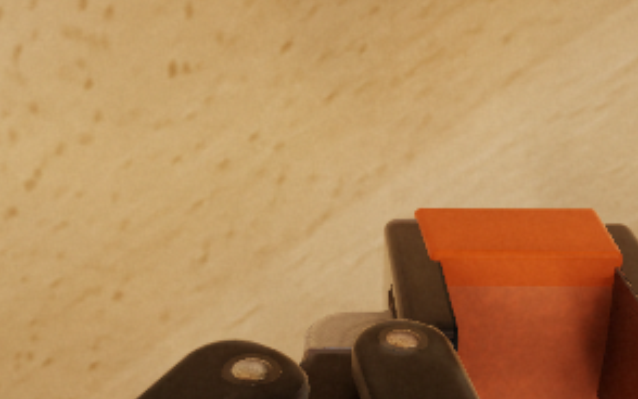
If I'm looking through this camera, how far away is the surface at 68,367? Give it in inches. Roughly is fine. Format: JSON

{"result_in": 9}

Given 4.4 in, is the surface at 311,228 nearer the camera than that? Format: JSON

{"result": false}

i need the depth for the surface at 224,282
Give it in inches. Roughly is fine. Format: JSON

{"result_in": 9}

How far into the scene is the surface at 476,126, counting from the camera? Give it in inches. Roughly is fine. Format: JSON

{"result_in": 8}

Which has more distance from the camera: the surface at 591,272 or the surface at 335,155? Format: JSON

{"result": "surface at 335,155"}

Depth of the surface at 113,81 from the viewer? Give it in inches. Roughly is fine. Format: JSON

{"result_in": 8}

